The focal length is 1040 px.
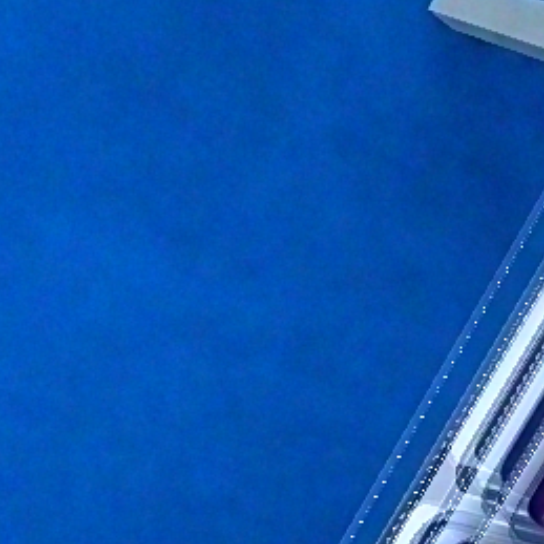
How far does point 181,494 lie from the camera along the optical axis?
1.19 m

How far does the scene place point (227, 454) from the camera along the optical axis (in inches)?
47.10

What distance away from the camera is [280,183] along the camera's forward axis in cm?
109.1

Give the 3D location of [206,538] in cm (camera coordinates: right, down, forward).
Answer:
(-7.8, 32.2, 123.1)

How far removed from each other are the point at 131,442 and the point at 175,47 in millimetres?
425

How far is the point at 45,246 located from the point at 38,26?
20.4cm

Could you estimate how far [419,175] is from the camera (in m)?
1.16

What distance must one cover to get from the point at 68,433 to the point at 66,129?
0.33m

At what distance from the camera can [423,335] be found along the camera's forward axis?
1252mm

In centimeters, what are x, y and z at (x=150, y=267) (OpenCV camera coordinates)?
(-12.3, -0.3, 106.5)

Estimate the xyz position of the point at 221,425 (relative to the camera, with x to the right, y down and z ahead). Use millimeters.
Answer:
(-57, 176, 1177)

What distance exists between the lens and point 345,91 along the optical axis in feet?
3.55

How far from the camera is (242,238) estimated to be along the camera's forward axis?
3.598 ft

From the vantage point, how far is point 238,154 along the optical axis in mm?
1058

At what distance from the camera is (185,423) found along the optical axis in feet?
3.79
